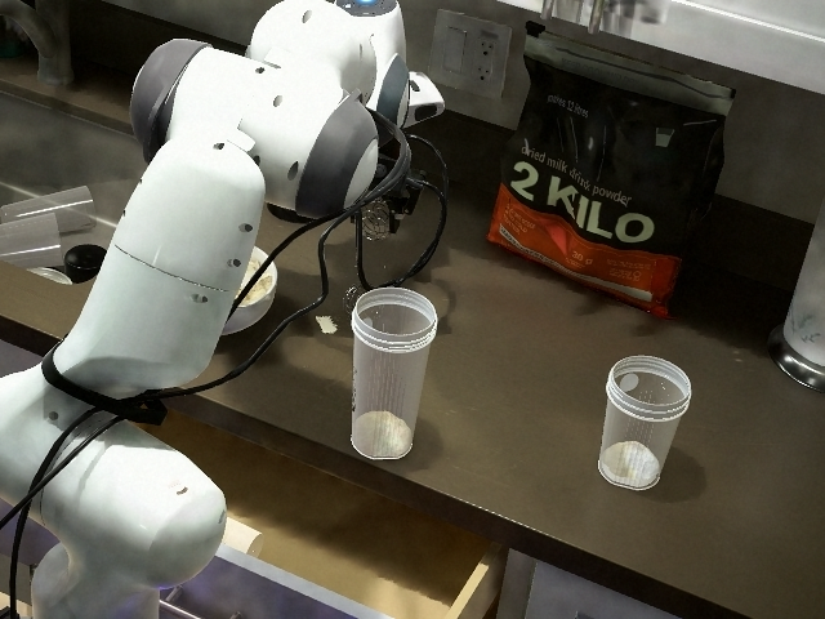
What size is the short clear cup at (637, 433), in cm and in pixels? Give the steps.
Physical size ≈ 15.1 cm
Edge pixels: (624, 487), (657, 357)
Size in pixels = √((657 − 624)² + (487 − 357)²) = 134 px
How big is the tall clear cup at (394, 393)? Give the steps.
Physical size ≈ 19.6 cm
Edge pixels: (394, 287), (394, 458)
Size in pixels = 458 − 287 = 171 px
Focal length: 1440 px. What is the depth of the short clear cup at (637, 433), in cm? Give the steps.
Depth = focal length × physical size ÷ size in pixels = 1440 × 15.1 ÷ 134 = 162.3 cm
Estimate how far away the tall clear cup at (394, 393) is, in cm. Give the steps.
Depth = focal length × physical size ÷ size in pixels = 1440 × 19.6 ÷ 171 = 165.1 cm
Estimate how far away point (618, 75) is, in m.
1.805
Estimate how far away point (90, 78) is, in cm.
229.2
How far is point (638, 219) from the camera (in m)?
1.825
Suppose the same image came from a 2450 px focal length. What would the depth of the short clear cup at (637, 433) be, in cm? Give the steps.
Depth = focal length × physical size ÷ size in pixels = 2450 × 15.1 ÷ 134 = 276.1 cm
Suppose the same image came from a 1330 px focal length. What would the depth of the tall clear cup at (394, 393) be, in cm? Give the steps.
Depth = focal length × physical size ÷ size in pixels = 1330 × 19.6 ÷ 171 = 152.4 cm
